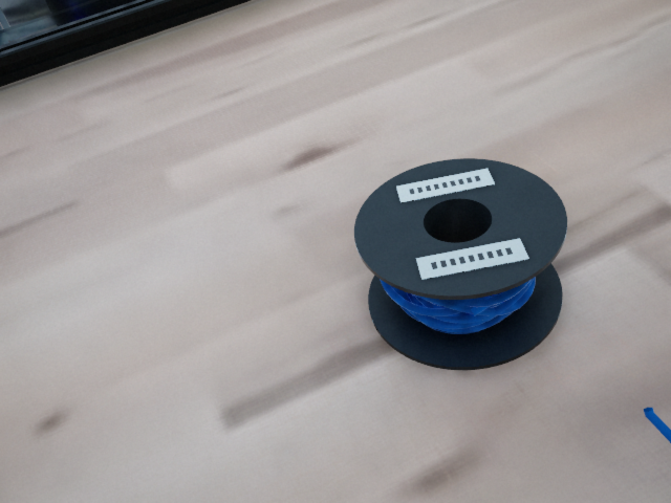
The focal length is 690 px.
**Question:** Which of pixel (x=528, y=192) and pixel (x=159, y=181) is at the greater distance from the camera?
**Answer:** pixel (x=159, y=181)

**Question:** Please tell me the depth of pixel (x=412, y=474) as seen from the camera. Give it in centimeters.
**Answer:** 20.9 centimetres

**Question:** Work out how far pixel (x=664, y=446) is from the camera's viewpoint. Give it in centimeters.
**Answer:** 20.1 centimetres

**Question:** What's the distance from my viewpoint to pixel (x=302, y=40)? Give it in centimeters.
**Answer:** 44.5 centimetres

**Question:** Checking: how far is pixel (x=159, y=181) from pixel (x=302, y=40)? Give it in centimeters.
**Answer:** 15.3 centimetres

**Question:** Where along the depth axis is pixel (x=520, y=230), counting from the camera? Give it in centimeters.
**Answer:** 22.6 centimetres

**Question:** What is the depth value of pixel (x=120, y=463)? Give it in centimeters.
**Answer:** 23.0 centimetres

